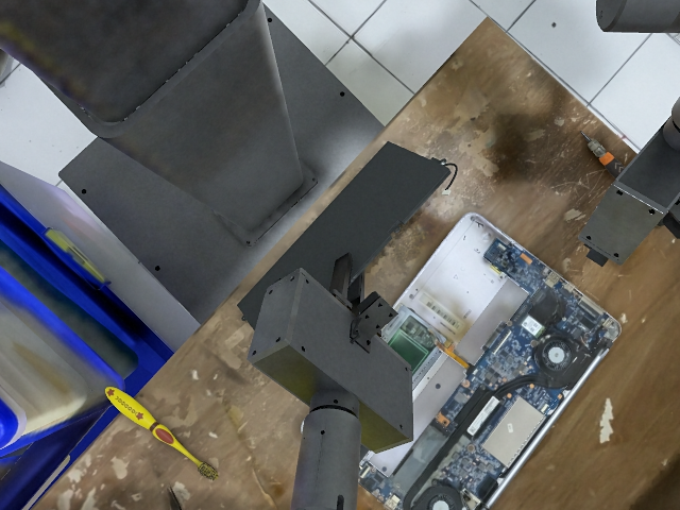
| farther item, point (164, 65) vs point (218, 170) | Point (218, 170) |
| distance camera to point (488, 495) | 61 centimetres |
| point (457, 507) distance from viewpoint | 61 centimetres |
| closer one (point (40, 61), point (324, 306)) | Point (40, 61) |
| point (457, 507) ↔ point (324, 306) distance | 33 centimetres |
